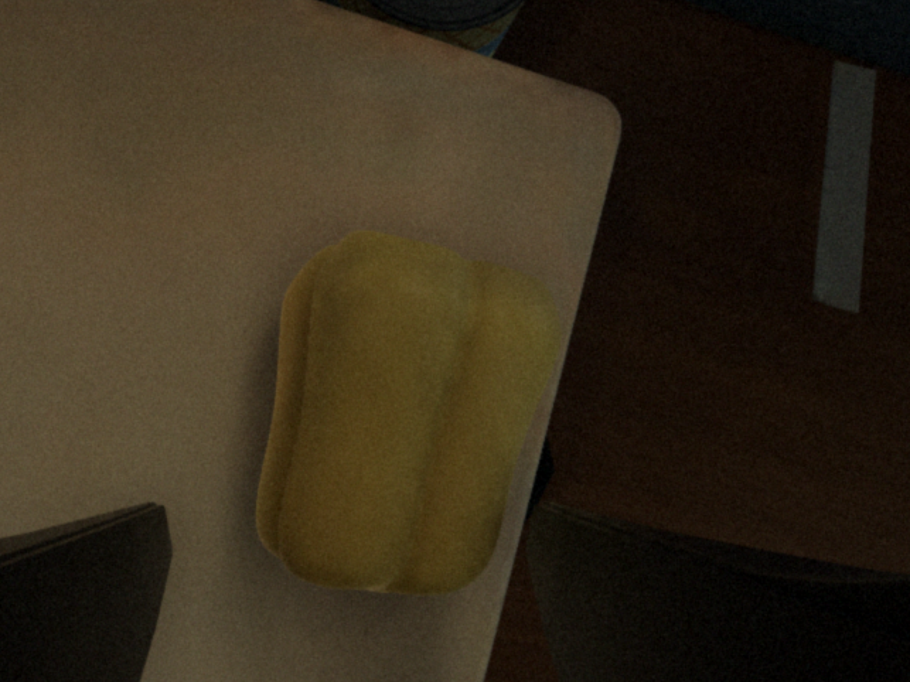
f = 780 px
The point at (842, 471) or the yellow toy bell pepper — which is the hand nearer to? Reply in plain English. I'd say the yellow toy bell pepper.
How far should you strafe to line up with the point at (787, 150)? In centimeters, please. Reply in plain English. 15.9 cm to the right.
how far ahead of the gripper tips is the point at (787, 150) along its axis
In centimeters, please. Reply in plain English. The point at (787, 150): 18.2 cm.
